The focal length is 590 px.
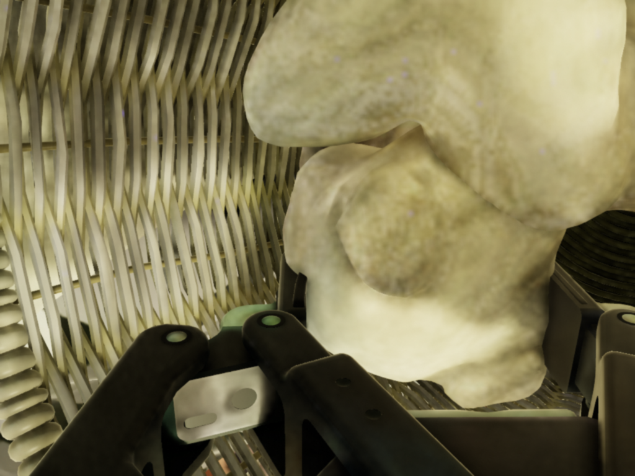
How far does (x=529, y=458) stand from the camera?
0.288 ft

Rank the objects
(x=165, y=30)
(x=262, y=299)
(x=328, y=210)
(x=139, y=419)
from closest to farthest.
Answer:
(x=139, y=419) → (x=328, y=210) → (x=165, y=30) → (x=262, y=299)

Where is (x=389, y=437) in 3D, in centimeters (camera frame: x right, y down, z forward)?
(1.0, 2.8, 8.2)

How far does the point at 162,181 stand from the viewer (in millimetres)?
183

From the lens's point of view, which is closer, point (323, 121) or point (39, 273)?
point (323, 121)

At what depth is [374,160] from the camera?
14.1 cm

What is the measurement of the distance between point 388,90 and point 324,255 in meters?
0.04

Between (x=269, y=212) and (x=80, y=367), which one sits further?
(x=269, y=212)

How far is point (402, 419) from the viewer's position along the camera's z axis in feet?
0.28

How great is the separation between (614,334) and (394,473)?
6.4 cm

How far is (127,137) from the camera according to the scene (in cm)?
17.2

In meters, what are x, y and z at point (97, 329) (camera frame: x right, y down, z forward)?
(-0.060, 0.025, 0.163)

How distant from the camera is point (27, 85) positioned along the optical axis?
146 mm

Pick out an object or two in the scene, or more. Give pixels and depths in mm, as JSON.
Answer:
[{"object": "woven wicker basket", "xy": [234, 28], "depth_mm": 184}]

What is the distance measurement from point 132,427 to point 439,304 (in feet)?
0.23

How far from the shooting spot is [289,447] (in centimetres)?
10.5

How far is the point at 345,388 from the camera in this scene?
0.09 meters

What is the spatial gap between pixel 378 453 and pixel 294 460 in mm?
29
